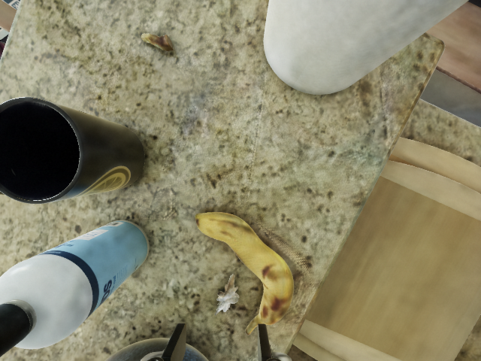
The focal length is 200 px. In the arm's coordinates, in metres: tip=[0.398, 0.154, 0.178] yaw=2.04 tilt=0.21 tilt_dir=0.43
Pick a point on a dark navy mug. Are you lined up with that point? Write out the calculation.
Dark navy mug: pixel (46, 153)
Going straight down, the gripper lands at: (230, 264)
Gap right in the image ≈ -0.189 m
Gap up in the image ≈ 0.143 m
Image right, in the arm's axes = (cos(yaw), sin(yaw)) = (cos(2.04), sin(2.04)) = (-0.452, 0.892)
Image up, in the arm's axes = (-sin(yaw), cos(yaw)) = (-0.892, -0.452)
Move = gap right × image right + gap up × image up = -0.189 × (-0.452, 0.892) + 0.143 × (-0.892, -0.452) = (-0.042, -0.233) m
Target = tip + move = (0.398, 0.154) + (-0.042, -0.233) = (0.356, -0.079) m
Length of the move = √((-0.042)² + (-0.233)²) = 0.237 m
Lined up (within 0.02 m)? 0.237 ≥ 0.02, so no
